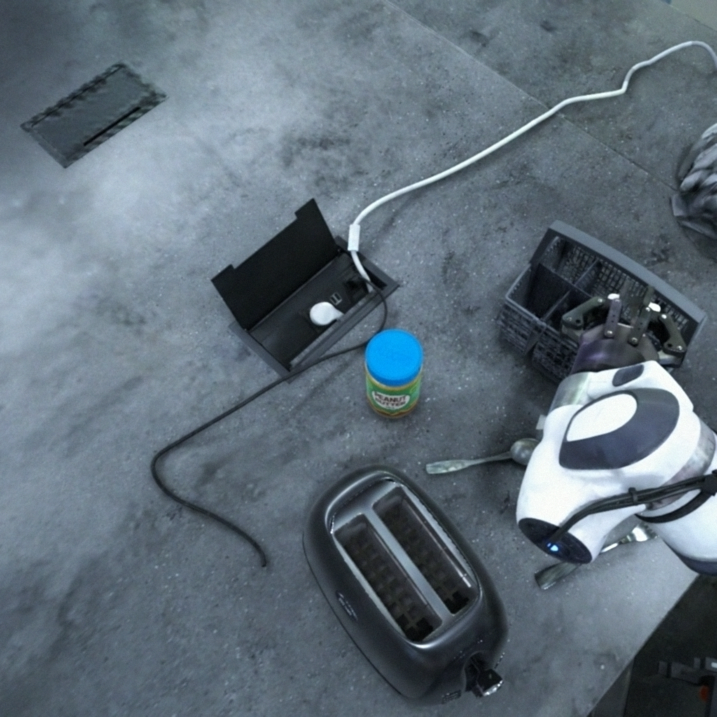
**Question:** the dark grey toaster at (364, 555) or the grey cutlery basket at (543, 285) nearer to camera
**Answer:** dark grey toaster

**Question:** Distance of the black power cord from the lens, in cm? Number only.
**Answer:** 115.0

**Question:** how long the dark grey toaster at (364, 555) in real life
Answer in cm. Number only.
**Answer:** 28.5

